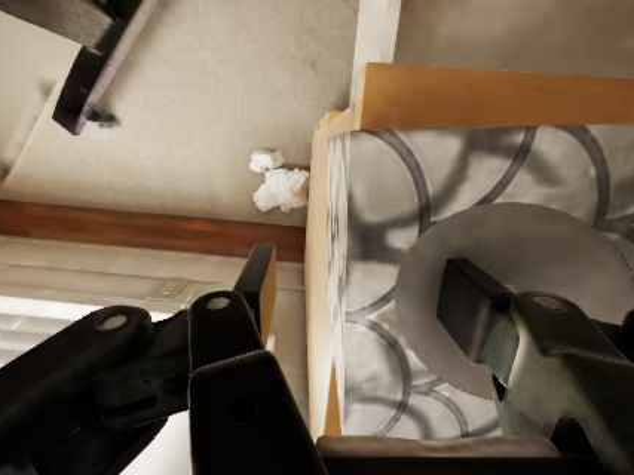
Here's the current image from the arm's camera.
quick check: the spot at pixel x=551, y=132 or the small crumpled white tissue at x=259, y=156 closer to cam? the spot at pixel x=551, y=132
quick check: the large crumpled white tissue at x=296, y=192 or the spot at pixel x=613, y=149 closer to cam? the spot at pixel x=613, y=149
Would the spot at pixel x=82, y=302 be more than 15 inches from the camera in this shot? yes
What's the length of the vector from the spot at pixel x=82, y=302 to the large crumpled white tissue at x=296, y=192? 65.4 centimeters
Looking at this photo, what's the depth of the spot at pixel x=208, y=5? 78.3 centimeters
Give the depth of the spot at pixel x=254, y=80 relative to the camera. 85.2 centimeters
